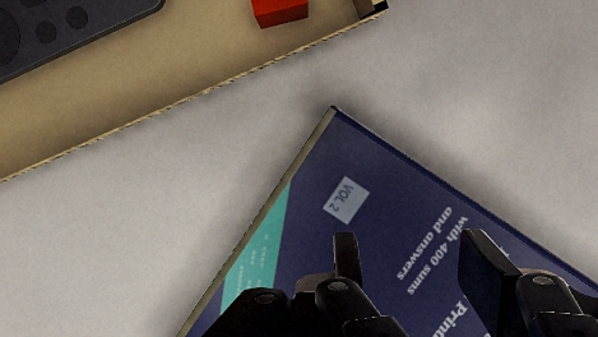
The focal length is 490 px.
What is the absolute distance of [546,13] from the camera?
28.4 centimetres

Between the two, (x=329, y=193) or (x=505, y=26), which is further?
(x=505, y=26)

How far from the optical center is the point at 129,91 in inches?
11.35

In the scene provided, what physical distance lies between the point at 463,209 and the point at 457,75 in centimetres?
8.2

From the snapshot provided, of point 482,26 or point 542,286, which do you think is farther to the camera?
point 482,26

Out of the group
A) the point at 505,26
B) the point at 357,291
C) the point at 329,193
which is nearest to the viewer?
the point at 357,291

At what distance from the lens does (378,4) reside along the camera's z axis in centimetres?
24.5

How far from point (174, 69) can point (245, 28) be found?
4.7cm

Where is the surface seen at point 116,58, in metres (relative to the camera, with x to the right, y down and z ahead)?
(-0.106, -0.063, 0.287)

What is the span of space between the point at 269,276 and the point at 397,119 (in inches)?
4.62

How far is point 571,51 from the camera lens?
285 millimetres

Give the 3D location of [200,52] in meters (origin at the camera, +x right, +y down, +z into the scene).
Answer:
(-0.057, -0.065, 0.286)

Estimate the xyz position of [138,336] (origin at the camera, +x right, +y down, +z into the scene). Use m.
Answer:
(-0.102, 0.107, 0.301)

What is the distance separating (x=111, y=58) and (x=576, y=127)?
272 millimetres

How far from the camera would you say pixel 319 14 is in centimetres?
28.3

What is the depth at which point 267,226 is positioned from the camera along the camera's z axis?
9.96 inches

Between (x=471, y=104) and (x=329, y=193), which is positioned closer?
(x=329, y=193)

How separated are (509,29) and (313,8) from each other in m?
0.111

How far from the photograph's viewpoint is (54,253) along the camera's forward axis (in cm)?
29.8

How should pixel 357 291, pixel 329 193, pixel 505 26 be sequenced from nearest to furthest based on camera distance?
1. pixel 357 291
2. pixel 329 193
3. pixel 505 26

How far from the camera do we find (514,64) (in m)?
0.286

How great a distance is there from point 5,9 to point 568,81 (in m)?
0.319

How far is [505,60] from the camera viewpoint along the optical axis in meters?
0.286
